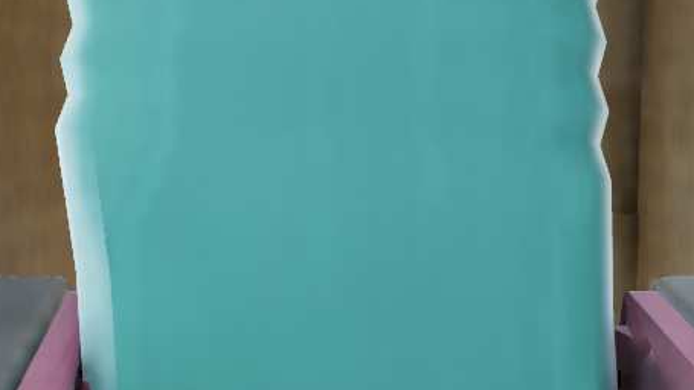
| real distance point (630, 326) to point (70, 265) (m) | 0.11 |
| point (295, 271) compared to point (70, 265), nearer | point (295, 271) |
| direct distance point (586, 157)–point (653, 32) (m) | 0.12 |
